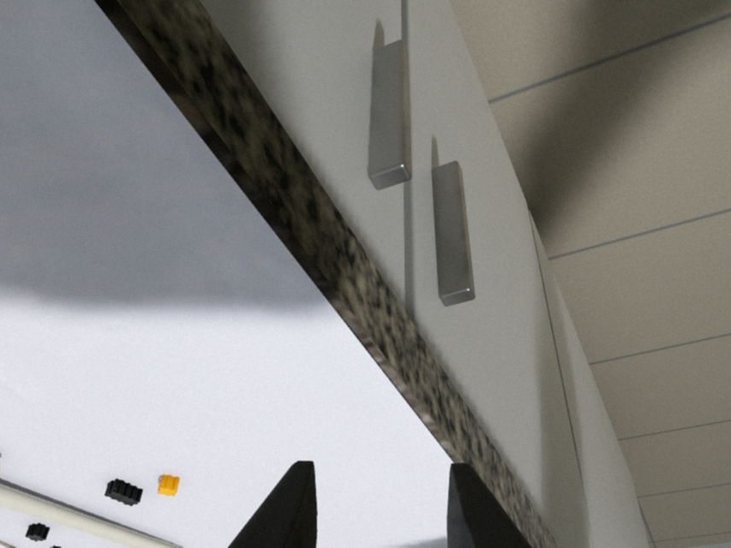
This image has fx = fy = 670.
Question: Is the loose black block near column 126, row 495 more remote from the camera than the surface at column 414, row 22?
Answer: no

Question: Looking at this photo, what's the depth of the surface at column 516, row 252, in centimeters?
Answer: That's 80.8 cm.

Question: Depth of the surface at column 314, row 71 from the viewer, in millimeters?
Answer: Somewhere near 302 mm.

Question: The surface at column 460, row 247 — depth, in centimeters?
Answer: Estimated at 41.5 cm.

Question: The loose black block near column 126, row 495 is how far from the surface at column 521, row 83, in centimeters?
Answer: About 94.2 cm apart.

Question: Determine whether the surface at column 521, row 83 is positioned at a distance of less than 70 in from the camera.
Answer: yes

